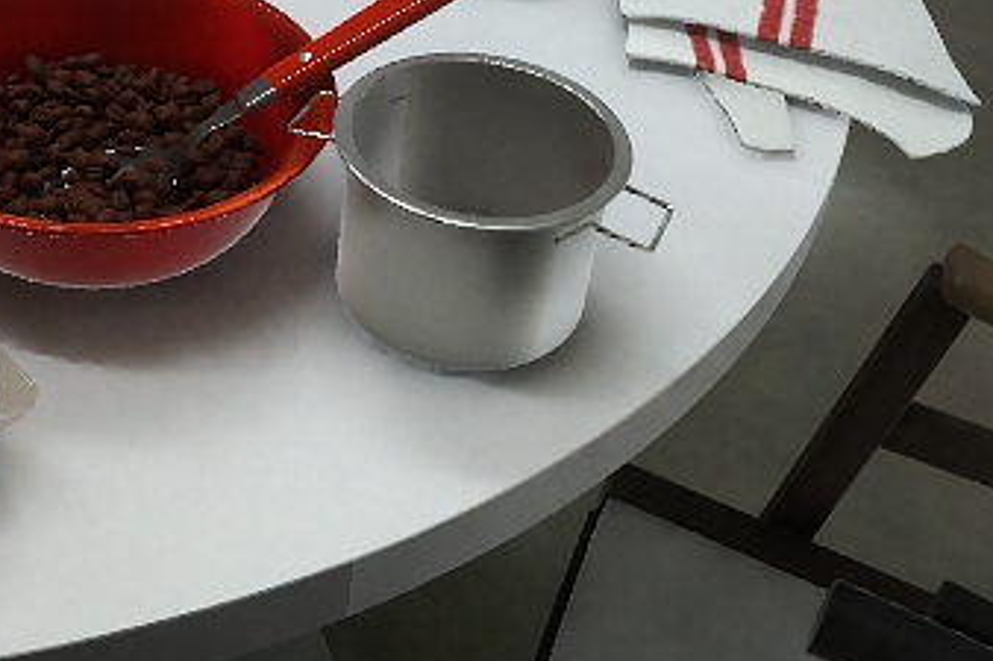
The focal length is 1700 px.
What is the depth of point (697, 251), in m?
0.639
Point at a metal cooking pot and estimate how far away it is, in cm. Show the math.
Position in the image: (483, 283)
Endpoints: (424, 56), (547, 351)
Size in the image = √((547 − 424)² + (351 − 56)²) = 320 px
Physical size ≈ 11.1 cm
Depth = focal length × physical size / size in the image = 1700 × 11.1 / 320 = 59.0 cm
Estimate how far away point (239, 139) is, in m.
0.616
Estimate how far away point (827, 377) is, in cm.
168.1
